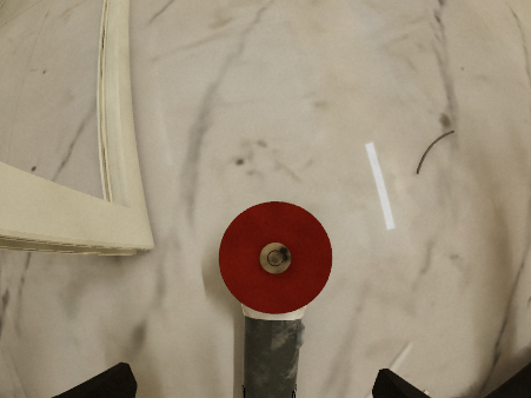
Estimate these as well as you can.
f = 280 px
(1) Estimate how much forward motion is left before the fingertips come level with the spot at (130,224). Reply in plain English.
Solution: Approx. 20.1 centimetres.
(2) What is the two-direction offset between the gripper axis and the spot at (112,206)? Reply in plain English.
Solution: Jog 15.1 centimetres to the left and 1.6 centimetres up.
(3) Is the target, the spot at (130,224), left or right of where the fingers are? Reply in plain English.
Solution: From what I can see, left.
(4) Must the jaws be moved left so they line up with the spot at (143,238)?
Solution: yes
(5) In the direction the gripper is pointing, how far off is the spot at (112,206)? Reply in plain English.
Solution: Roughly 17.8 centimetres ahead of the tips.
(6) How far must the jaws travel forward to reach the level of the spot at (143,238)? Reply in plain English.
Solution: Roughly 21.8 centimetres ahead of the tips.
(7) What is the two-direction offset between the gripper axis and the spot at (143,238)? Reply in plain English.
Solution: Aligning the claw with the spot at (143,238) in gripper coordinates takes 14.1 centimetres to the left and 3.3 centimetres down.
